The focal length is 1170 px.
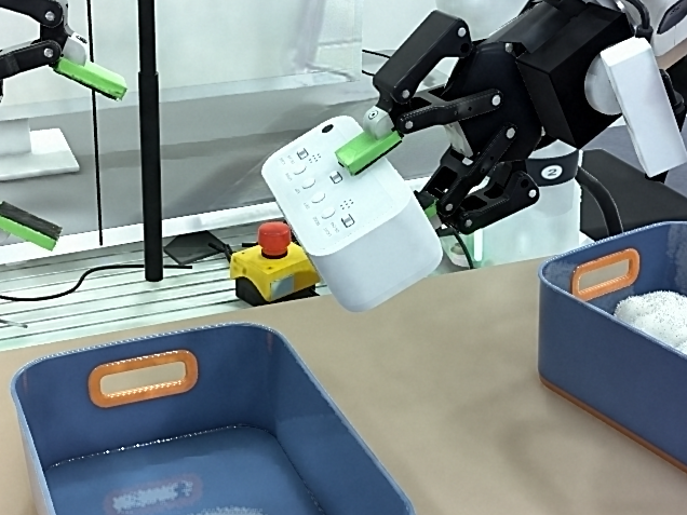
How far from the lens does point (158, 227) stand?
55.70 inches

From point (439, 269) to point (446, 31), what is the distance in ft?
2.716

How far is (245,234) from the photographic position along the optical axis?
1.599m

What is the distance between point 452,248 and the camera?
1.472 meters

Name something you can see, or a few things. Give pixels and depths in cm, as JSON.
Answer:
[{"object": "white rounded box", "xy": [366, 251], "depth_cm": 64.3}]

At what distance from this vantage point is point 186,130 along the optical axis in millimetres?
1803

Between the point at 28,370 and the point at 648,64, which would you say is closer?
the point at 648,64

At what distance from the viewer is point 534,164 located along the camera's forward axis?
1381mm

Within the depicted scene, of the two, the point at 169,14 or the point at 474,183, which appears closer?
the point at 474,183

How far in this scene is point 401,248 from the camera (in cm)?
64.8

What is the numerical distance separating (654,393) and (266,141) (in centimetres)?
98.8

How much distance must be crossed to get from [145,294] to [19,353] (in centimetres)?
42.5

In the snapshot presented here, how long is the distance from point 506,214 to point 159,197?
73.6cm

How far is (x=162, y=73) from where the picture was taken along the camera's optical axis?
167.6 centimetres

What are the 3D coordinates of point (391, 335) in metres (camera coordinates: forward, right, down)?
(1.051, 0.043, 0.070)

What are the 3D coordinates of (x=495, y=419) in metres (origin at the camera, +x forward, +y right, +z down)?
(0.932, 0.120, 0.128)

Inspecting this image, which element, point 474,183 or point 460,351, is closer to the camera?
point 474,183

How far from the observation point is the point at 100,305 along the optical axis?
55.16 inches
